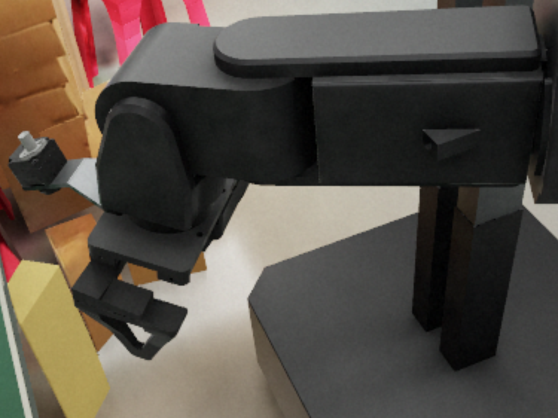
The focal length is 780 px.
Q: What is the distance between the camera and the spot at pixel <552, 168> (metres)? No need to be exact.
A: 0.36
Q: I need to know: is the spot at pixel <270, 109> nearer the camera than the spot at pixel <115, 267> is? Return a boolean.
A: True
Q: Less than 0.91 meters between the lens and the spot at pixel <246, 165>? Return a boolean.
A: True
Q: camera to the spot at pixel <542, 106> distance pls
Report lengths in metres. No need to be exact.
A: 0.35
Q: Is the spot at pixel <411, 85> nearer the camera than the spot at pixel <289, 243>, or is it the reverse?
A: spot at pixel <411, 85>
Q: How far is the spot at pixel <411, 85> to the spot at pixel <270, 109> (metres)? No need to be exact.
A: 0.07
